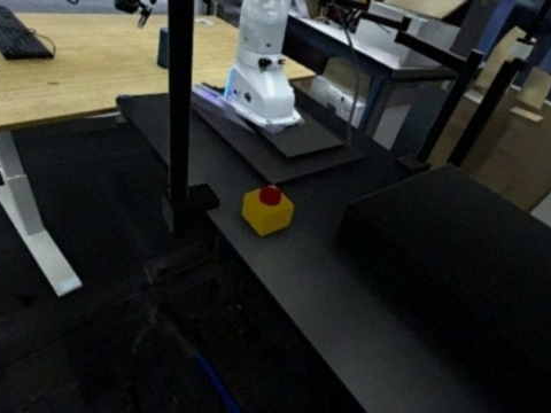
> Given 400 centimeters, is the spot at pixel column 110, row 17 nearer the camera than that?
yes
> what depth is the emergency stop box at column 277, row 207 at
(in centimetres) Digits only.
61.5
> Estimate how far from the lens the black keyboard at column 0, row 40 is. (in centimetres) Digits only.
108.4
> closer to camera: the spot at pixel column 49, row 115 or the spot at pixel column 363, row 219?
spot at pixel column 363, row 219
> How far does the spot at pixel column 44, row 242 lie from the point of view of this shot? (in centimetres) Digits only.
143.5
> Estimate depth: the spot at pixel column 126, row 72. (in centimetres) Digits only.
116.3
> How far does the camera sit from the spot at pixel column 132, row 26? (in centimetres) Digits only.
149.3
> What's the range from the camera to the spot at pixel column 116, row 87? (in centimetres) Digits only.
107.4
